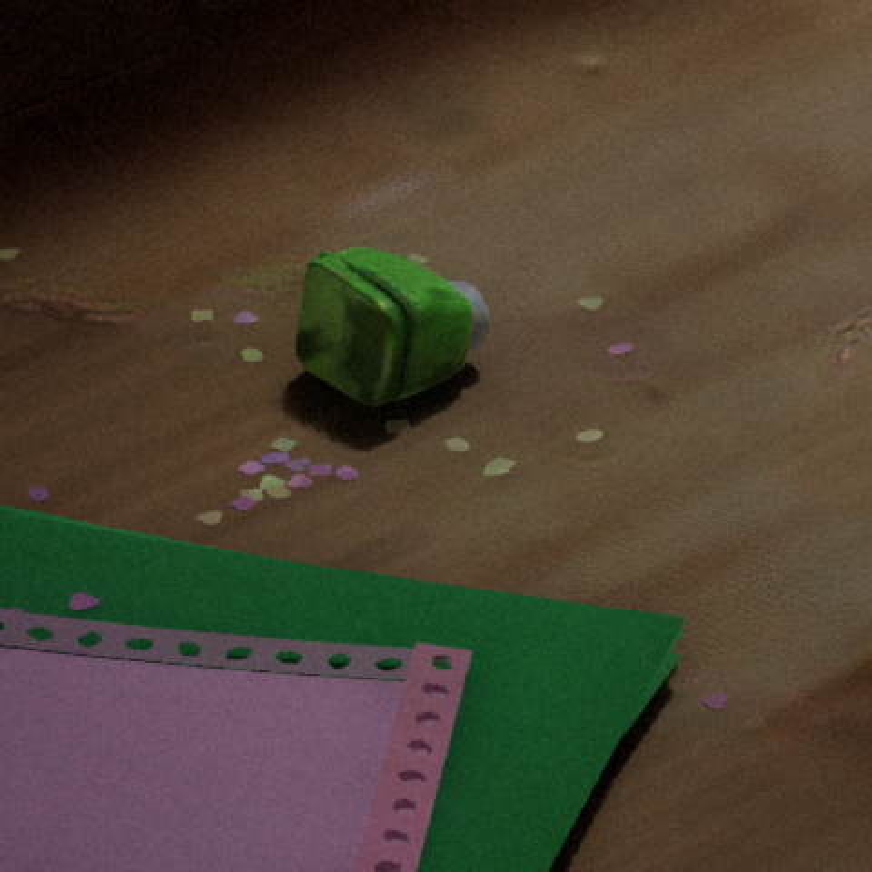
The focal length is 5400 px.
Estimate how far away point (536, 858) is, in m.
0.99
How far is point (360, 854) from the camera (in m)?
0.99
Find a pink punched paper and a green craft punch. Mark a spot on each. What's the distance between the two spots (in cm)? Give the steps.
Pink punched paper: pixel (211, 654), depth ≈ 104.8 cm
Green craft punch: pixel (398, 331), depth ≈ 113.0 cm
Difference across the image ≈ 7.2 cm
Depth difference = 113.0 − 104.8 = 8.2 cm
Distance = √(difference across the image² + depth difference²) = √(7.2² + 8.2²) = 10.9 cm
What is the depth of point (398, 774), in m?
1.01
